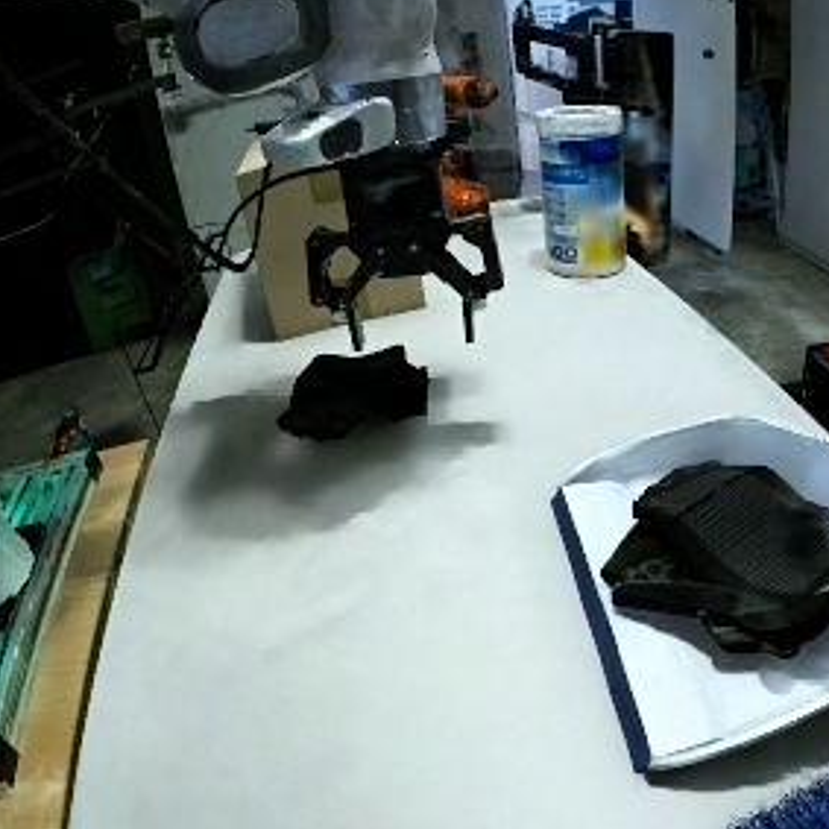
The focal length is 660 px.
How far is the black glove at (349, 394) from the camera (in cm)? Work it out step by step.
Real span ≈ 13.3 cm
Edges: (290, 402), (427, 385)
Apparent span = √((427 - 290)² + (402 - 385)²) = 138 px
Depth = focal length · real span / apparent span = 660 · 13.3 / 138 = 63.6 cm
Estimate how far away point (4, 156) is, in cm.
92.4
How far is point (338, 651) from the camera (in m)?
0.396
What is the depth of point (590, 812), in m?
0.297
